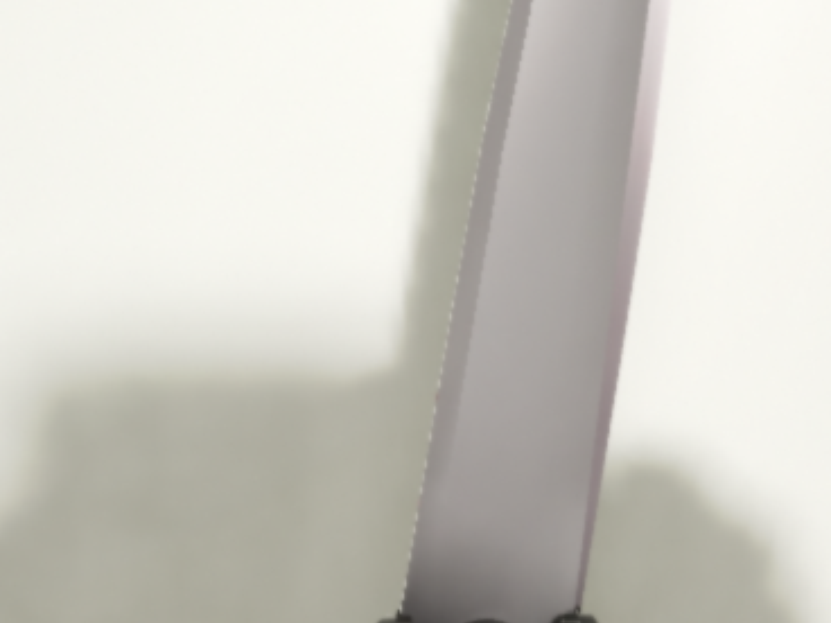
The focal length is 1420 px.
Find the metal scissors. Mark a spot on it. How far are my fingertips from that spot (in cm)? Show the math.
Where the fingertips would meet: at (488, 618), depth ≈ 9.8 cm
Metal scissors: at (545, 102), depth ≈ 8.1 cm
Forward = object depth − fingertip depth = 8.1 − 9.8 = -1.7 cm
Right of the fingertips ≈ 0.4 cm
Down from the fingertips ≈ -3.3 cm
Total distance = √(forward² + right² + down²) = √((-1.7)² + 0.4² + (-3.3)²) = 3.7 cm
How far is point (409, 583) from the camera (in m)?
0.092
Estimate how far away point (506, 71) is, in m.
0.081
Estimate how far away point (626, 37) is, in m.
0.081
